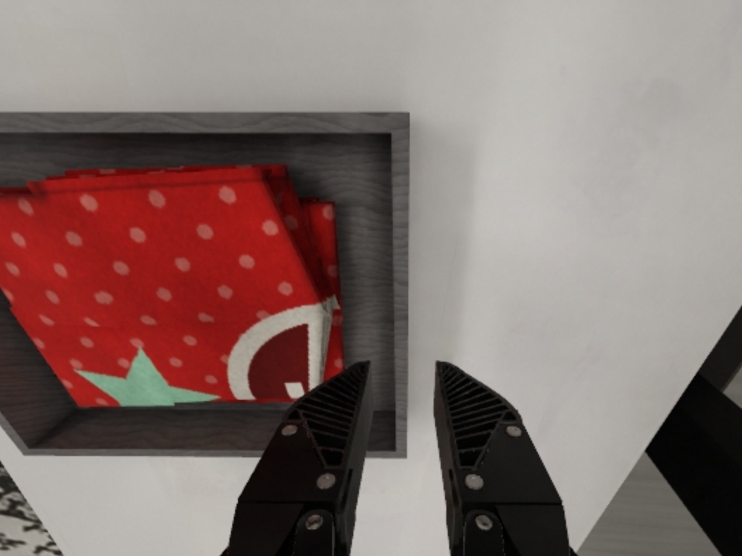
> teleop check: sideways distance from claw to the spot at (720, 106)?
Right 16.8 cm
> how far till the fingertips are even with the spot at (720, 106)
About 7.1 cm
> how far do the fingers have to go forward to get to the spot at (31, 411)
About 7.8 cm
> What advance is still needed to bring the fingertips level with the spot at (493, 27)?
About 6.6 cm
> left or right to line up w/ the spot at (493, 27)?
Right
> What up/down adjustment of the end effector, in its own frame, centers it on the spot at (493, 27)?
Up 15.9 cm
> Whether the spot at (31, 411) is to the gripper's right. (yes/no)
No
